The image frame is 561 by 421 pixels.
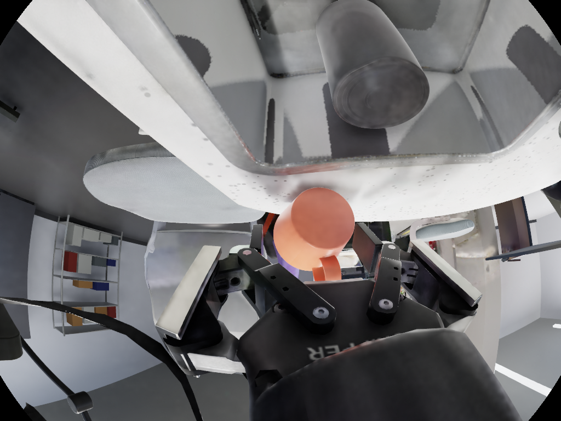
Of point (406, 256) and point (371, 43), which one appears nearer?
point (371, 43)

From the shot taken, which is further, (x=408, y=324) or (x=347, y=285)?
(x=347, y=285)

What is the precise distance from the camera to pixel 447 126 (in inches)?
4.09

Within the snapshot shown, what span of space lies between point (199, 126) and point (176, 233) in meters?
0.785

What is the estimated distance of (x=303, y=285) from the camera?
0.277 ft

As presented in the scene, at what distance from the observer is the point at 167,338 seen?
0.204ft

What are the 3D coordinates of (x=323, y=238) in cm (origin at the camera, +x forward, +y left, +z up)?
(13.8, -2.7, -1.7)

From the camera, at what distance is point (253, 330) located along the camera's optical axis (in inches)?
2.78

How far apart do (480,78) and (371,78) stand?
107 millimetres

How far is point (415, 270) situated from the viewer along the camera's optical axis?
0.379 feet

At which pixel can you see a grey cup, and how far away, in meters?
(361, 61), 0.062 meters

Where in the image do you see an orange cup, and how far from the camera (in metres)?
(318, 209), 0.146 metres

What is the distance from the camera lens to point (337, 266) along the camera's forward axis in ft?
0.462

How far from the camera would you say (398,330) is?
0.066m

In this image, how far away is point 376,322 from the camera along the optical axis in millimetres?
70

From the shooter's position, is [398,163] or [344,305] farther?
[398,163]

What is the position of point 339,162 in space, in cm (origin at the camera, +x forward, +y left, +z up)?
(11.8, -3.2, 2.6)

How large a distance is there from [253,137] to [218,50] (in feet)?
0.164

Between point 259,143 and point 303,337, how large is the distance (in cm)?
9.7
